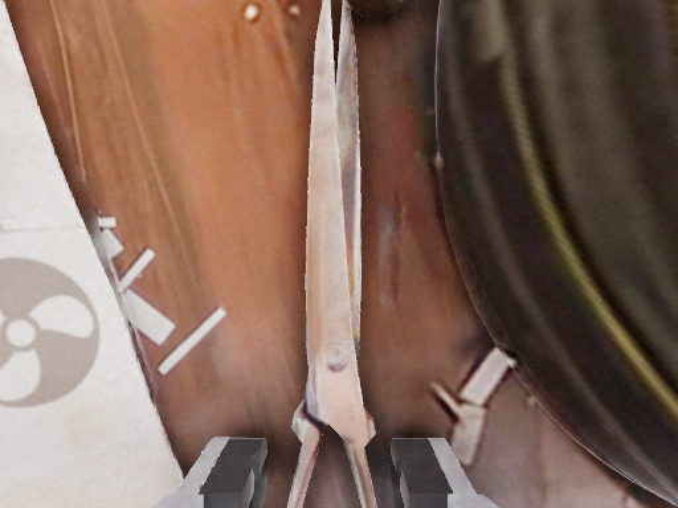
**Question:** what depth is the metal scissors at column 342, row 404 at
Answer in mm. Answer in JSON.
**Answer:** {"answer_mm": 65}

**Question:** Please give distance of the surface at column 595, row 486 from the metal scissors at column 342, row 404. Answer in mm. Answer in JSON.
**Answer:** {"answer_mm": 82}

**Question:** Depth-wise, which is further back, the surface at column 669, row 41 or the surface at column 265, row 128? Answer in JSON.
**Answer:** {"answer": "surface at column 265, row 128"}

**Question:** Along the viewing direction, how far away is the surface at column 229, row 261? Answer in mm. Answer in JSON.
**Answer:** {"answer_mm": 69}

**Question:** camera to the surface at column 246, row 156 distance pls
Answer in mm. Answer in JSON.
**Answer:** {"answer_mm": 68}

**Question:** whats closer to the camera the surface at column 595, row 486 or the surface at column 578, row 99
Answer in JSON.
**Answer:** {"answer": "surface at column 578, row 99"}

